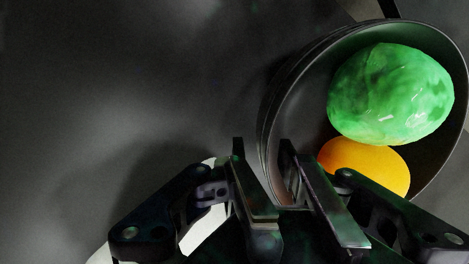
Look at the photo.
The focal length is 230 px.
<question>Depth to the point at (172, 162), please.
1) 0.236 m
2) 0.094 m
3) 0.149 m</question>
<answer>1</answer>
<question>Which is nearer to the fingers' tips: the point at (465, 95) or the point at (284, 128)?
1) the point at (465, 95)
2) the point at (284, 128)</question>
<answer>2</answer>
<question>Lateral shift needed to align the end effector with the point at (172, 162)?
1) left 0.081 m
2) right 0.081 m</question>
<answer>1</answer>
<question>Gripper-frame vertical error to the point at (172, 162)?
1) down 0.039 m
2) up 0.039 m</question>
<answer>1</answer>
